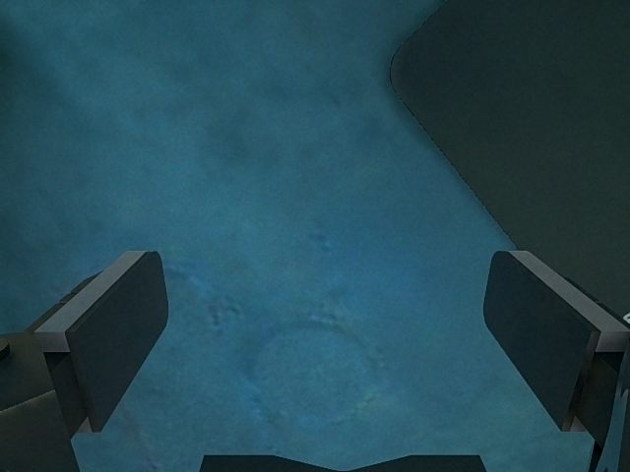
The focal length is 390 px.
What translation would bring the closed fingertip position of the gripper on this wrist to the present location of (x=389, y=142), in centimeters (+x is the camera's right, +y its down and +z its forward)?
(3.3, -5.7, 8.2)

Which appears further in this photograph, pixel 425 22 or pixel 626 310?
pixel 626 310

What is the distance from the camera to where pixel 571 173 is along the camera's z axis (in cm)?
20.0

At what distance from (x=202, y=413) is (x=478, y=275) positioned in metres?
0.189

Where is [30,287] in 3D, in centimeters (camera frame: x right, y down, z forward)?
(-15.0, 2.7, 20.5)

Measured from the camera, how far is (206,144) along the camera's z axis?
18.5cm

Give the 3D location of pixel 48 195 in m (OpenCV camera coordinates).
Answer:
(-0.129, -0.020, 0.188)

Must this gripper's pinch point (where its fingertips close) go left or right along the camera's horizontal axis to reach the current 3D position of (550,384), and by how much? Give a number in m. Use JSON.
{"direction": "right", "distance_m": 0.043}

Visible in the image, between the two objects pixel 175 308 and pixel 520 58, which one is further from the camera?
pixel 175 308

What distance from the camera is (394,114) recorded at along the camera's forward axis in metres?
0.186

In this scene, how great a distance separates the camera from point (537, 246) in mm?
215

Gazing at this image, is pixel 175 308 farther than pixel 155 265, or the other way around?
pixel 175 308

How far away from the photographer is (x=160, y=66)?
171 mm

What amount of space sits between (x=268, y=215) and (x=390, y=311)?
3.59 inches

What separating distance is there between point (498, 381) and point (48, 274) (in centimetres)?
27.4

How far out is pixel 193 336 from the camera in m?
0.224

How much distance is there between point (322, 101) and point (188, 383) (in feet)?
0.594

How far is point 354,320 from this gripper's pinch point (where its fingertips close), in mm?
127

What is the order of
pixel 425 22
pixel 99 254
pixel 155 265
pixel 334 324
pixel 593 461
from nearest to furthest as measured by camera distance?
pixel 593 461
pixel 155 265
pixel 425 22
pixel 99 254
pixel 334 324

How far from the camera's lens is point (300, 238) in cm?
20.6

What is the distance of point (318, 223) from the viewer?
0.204 meters

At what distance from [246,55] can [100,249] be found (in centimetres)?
12.1

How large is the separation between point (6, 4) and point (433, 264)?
22.9 cm

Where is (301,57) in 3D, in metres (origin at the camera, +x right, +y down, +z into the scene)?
(-0.006, -0.080, 0.174)

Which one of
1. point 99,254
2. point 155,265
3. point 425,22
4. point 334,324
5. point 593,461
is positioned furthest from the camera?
point 334,324

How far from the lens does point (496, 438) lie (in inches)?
10.74

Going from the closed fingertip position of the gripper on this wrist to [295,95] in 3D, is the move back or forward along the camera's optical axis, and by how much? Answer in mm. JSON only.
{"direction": "forward", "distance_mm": 71}
